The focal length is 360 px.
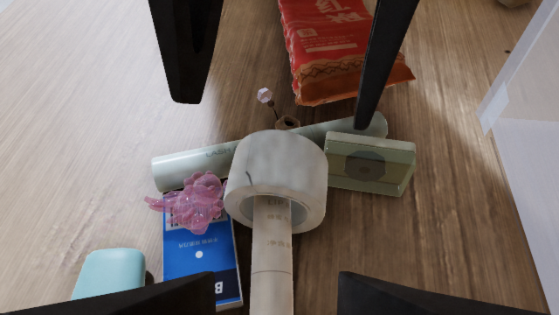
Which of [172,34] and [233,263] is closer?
[172,34]

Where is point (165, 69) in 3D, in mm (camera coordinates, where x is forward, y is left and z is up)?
(98, 31, 24)

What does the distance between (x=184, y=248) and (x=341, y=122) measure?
0.296 ft

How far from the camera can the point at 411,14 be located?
79mm

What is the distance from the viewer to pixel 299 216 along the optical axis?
148mm

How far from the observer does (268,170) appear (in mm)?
127

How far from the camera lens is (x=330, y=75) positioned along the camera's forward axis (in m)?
0.18

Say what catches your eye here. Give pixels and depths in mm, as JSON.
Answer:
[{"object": "small pale green box", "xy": [362, 164], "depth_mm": 151}]

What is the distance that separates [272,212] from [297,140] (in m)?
0.03

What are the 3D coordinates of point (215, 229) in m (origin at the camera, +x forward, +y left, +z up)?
(0.150, 0.026, -0.030)

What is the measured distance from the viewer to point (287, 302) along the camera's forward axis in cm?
12.3

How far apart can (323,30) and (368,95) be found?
123 millimetres

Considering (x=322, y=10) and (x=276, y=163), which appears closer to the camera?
(x=276, y=163)

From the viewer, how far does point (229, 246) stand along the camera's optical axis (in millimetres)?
145

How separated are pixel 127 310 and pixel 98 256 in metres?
0.11

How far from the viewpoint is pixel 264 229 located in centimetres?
13.5

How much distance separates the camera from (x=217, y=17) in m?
0.12

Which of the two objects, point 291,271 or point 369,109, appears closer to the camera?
point 369,109
